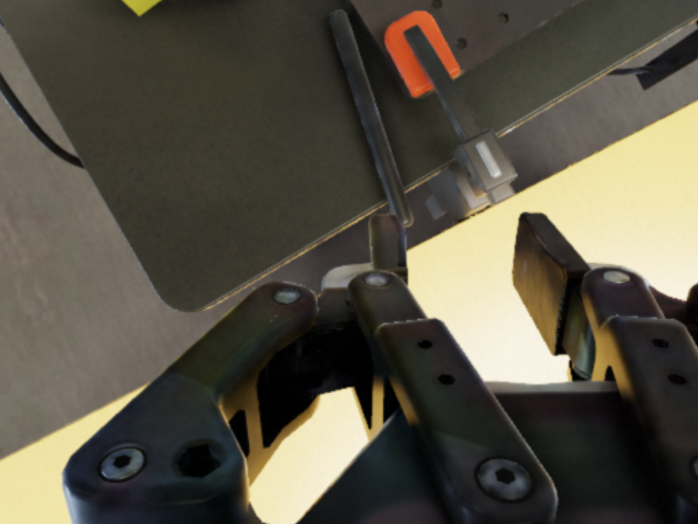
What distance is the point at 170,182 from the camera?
0.34 meters

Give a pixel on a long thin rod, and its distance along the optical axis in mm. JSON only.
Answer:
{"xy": [375, 144], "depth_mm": 325}

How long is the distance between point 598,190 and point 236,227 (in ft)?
0.71

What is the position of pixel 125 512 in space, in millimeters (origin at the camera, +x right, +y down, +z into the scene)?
(-28, 31, 76)

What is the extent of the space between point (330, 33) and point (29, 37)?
0.17m

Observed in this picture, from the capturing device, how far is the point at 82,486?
0.08m

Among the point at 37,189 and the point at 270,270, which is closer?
the point at 270,270

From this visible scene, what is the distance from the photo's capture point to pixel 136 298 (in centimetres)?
137.0

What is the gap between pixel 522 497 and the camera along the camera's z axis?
0.228 ft

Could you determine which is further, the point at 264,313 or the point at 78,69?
the point at 78,69

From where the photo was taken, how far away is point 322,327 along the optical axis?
11.9cm

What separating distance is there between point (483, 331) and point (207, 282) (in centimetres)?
16.6

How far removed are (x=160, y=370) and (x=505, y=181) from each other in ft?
4.00

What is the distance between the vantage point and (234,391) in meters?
0.10

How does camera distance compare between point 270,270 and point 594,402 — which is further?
point 270,270

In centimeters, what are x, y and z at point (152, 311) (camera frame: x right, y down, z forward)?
(-44.6, 11.1, 136.9)

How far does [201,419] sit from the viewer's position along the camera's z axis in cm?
8.7

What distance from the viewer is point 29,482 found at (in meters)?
0.38
